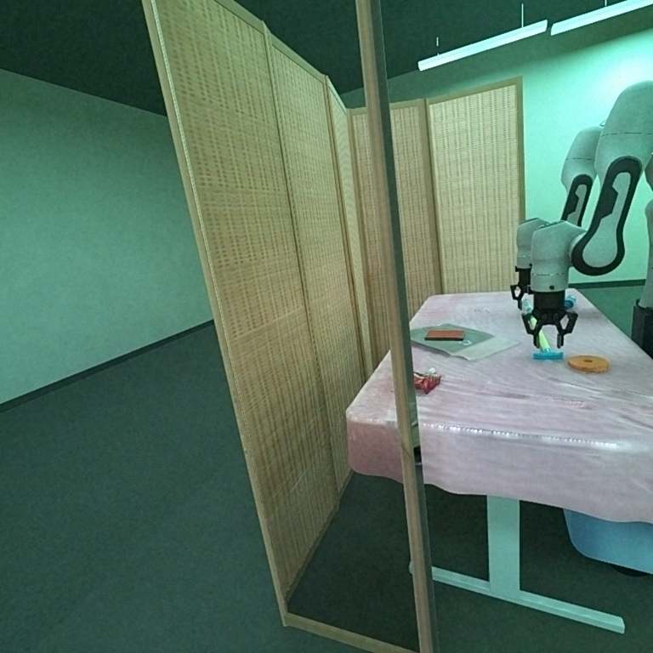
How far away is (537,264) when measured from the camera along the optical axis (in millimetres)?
955

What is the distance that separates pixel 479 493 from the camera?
0.758m

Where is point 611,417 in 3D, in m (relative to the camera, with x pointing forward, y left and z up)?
(0.709, -0.570, -0.181)

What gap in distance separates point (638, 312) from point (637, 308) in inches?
0.98

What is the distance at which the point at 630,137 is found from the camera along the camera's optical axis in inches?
30.84

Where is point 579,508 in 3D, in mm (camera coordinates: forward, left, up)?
(680, -485, -348)

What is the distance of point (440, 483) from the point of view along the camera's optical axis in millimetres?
791

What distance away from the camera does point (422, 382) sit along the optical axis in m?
0.921

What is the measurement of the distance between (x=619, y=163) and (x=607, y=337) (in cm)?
55.2

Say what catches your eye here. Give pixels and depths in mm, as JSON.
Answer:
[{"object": "orange disc", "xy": [586, 361], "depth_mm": 941}]

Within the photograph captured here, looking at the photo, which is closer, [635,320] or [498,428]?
[498,428]

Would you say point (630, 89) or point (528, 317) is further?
point (528, 317)

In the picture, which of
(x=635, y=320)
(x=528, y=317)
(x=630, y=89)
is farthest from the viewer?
(x=635, y=320)

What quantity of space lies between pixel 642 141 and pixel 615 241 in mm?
220

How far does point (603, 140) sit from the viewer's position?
828 millimetres

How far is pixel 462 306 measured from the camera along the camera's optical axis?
1.714 m

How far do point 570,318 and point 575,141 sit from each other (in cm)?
67.9

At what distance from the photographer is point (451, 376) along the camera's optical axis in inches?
38.31
